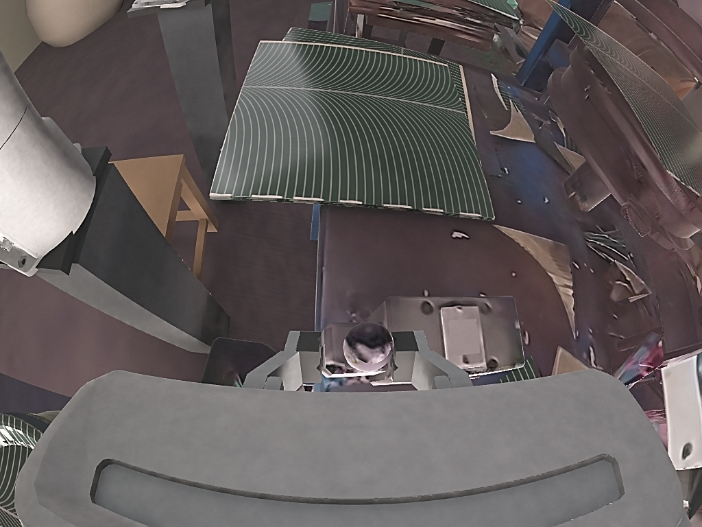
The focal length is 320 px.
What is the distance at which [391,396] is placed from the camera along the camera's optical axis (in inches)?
3.62

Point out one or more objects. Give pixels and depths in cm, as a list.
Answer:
- green striped sheet (359, 130): 42.3 cm
- tan scrap (558, 259): 40.6 cm
- shiny lever knob (370, 355): 12.1 cm

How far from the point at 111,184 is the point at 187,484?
1.340 ft

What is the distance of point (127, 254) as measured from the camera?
388 mm

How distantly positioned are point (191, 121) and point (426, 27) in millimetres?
712

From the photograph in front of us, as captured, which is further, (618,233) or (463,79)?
(463,79)

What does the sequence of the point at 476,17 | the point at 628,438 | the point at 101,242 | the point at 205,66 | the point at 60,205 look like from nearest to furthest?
the point at 628,438 → the point at 60,205 → the point at 101,242 → the point at 476,17 → the point at 205,66

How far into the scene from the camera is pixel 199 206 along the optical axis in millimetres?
1025

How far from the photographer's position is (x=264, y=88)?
43.2 cm

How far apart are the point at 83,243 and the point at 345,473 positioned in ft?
1.25

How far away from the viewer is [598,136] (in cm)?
27.9

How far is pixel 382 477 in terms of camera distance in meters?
0.07

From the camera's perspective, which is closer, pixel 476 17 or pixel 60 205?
pixel 60 205

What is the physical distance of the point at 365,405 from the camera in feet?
0.29

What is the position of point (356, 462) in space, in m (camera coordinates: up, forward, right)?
(-0.049, 0.070, 0.001)

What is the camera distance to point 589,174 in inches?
16.12

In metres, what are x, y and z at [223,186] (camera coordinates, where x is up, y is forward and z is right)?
(0.092, 0.357, -0.152)

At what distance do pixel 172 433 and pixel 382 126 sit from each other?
1.457ft
